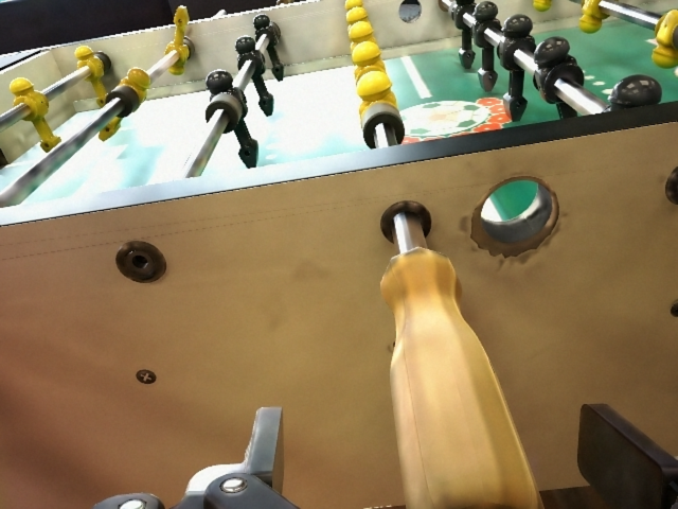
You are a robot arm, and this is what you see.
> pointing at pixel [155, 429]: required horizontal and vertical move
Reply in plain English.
The planar move that aligns the end effector with pixel [155, 429] is 149 mm to the left and 104 mm down.
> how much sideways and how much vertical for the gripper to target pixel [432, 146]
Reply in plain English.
Getting the TCP in line with pixel [432, 146] takes 28 mm to the right and 89 mm up.
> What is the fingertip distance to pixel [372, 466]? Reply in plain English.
From the end effector fingertips to pixel [372, 466] it is 255 mm.
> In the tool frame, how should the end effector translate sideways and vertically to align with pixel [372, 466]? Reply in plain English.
The sideways and vertical offset from the gripper's axis to pixel [372, 466] is 7 mm to the right and 142 mm down.
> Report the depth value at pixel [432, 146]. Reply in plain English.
From the viewpoint of this photo, pixel [432, 146] is 278 mm away.
